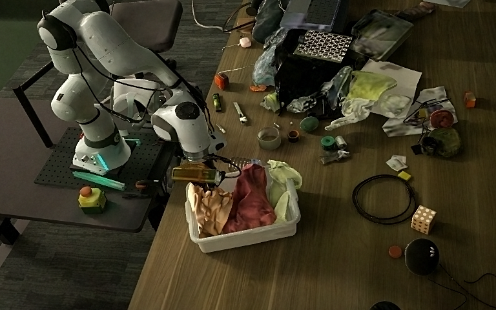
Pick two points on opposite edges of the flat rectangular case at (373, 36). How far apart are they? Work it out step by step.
True span ≈ 21.2 cm
Endpoints: (352, 29), (398, 46)
Span in pixels = √((398 − 352)² + (46 − 29)²) = 49 px
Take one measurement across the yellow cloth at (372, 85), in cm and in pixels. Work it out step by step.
True span ≈ 16.7 cm
Endpoints: (352, 85), (396, 86)
Span in pixels = √((396 − 352)² + (86 − 85)²) = 44 px
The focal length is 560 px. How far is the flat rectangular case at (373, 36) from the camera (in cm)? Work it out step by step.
Distance from the camera = focal length × true span / span in pixels = 560 × 21.2 / 49 = 242.3 cm
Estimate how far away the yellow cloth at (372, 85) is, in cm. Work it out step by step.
Distance from the camera = focal length × true span / span in pixels = 560 × 16.7 / 44 = 212.5 cm
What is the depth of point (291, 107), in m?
2.215
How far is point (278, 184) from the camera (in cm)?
194.5
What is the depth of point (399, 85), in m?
2.252
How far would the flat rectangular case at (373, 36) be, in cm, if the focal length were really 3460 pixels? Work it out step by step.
Distance from the camera = focal length × true span / span in pixels = 3460 × 21.2 / 49 = 1497.0 cm
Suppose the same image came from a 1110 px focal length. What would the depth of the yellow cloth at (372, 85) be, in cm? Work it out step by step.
Distance from the camera = focal length × true span / span in pixels = 1110 × 16.7 / 44 = 421.3 cm
